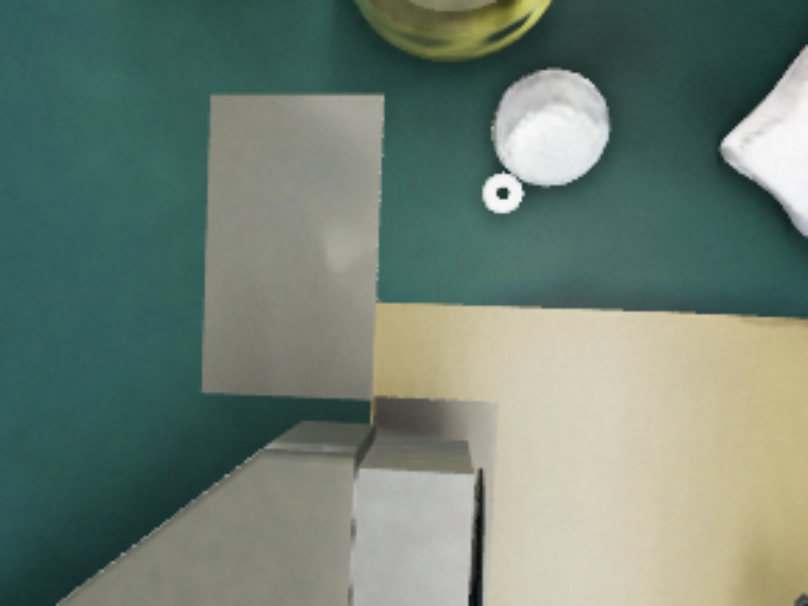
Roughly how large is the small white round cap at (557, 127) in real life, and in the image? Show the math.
Actual size: about 4.7 cm
Edge pixels: (490, 127), (608, 127)
Apparent size = 608 - 490 = 118 px
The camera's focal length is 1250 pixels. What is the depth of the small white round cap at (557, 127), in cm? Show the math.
Depth = focal length * actual size / apparent size = 1250 * 4.7 / 118 = 49.8 cm
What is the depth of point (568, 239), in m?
0.520
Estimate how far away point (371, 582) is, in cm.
41.5
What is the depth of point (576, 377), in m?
0.519
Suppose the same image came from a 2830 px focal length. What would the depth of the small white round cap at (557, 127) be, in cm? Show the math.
Depth = focal length * actual size / apparent size = 2830 * 4.7 / 118 = 112.7 cm
